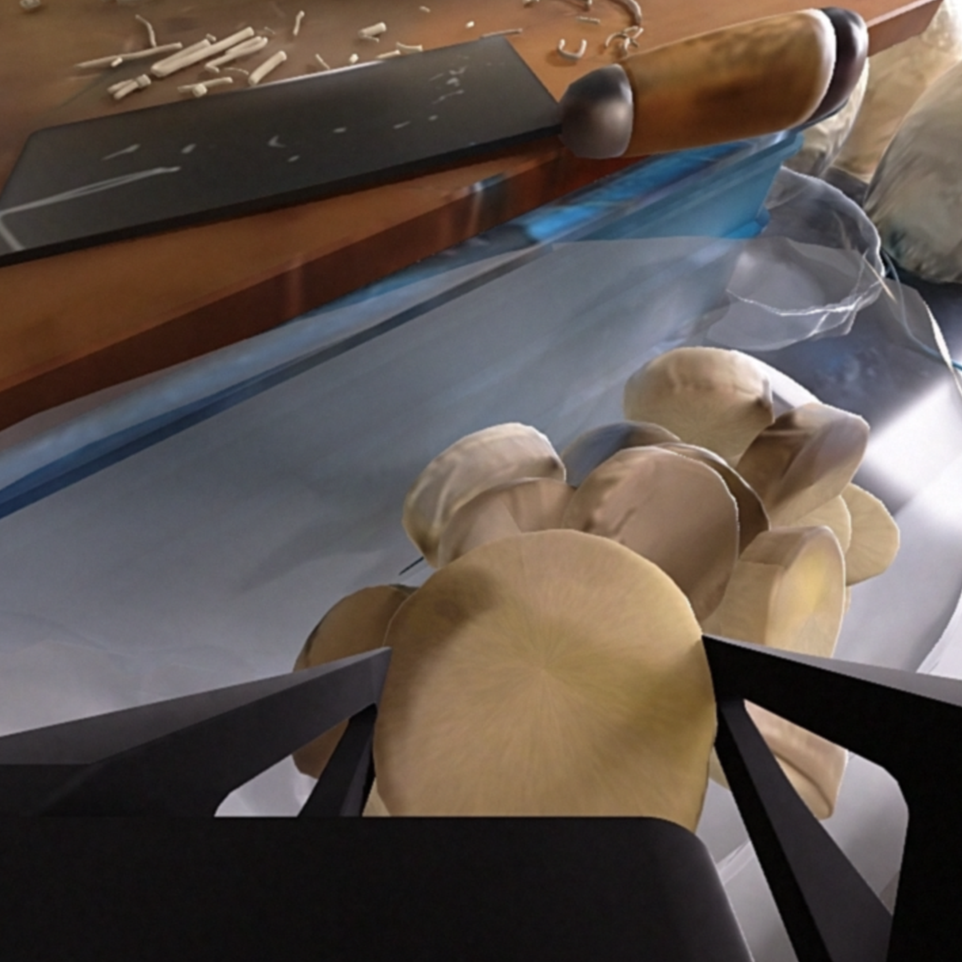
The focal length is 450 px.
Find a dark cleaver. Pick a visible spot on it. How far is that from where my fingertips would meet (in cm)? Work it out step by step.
Where the fingertips would meet: at (546, 667), depth ≈ 11.2 cm
Dark cleaver: at (79, 205), depth ≈ 12.8 cm
Forward = object depth - fingertip depth = 12.8 - 11.2 = 1.6 cm
Right of the fingertips ≈ -13.3 cm
Down from the fingertips ≈ -12.5 cm
Distance = √(forward² + right² + down²) = √(1.6² + (-13.3)² + (-12.5)²) = 18.3 cm
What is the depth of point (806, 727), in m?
0.068
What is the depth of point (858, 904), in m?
0.069
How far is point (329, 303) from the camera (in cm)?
13.6
